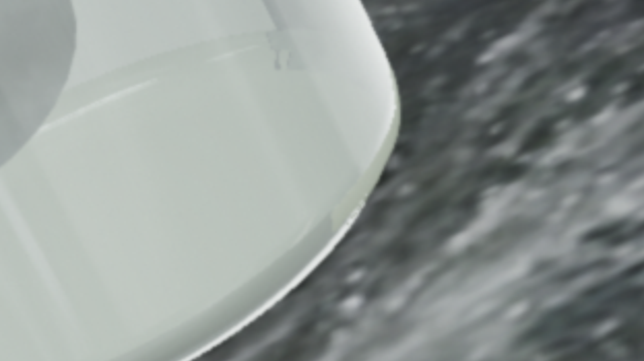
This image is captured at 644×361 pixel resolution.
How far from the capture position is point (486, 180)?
0.367 meters

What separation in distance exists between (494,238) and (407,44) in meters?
0.054

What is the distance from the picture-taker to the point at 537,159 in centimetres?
36.6

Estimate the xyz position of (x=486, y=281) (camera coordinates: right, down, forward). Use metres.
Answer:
(0.016, 0.010, 0.348)

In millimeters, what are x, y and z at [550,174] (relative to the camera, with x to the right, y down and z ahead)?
(23, -1, 362)

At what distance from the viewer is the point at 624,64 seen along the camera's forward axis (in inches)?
14.82

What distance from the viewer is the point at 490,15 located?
0.402m

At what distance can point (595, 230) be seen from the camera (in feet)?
1.140

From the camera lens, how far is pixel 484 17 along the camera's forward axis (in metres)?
0.402

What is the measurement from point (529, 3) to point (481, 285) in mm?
61

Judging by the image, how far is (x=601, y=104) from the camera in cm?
37.1

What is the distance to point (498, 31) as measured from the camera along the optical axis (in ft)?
1.302

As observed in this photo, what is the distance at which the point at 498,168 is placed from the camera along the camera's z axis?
368 millimetres

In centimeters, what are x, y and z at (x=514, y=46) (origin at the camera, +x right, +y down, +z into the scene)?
(2.1, -1.5, 39.2)
